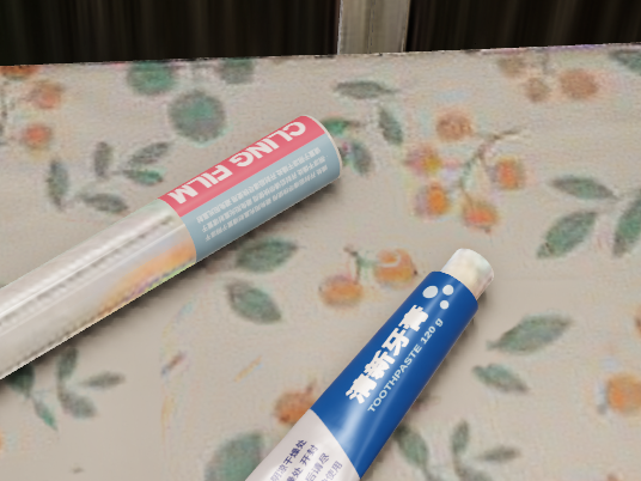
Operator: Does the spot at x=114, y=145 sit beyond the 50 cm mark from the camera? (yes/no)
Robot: Yes
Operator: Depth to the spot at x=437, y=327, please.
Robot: The depth of the spot at x=437, y=327 is 103.4 cm.
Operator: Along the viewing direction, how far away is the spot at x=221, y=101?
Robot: Judging by eye, the spot at x=221, y=101 is 115.8 cm from the camera.
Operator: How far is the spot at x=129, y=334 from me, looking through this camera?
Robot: The camera is separated from the spot at x=129, y=334 by 106.1 cm.
